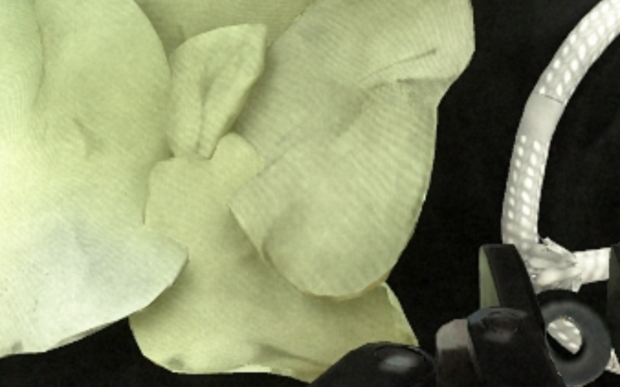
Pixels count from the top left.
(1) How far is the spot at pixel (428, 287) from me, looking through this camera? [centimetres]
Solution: Close to 28.7 centimetres.
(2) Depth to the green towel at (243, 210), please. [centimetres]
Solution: It's 24.5 centimetres away.
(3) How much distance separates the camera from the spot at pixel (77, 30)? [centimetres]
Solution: Estimated at 24.5 centimetres.
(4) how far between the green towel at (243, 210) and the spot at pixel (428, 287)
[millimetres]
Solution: Somewhere around 82 millimetres.
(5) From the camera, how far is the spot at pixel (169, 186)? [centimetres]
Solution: 25.2 centimetres or so.
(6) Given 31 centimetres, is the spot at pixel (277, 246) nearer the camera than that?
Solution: yes
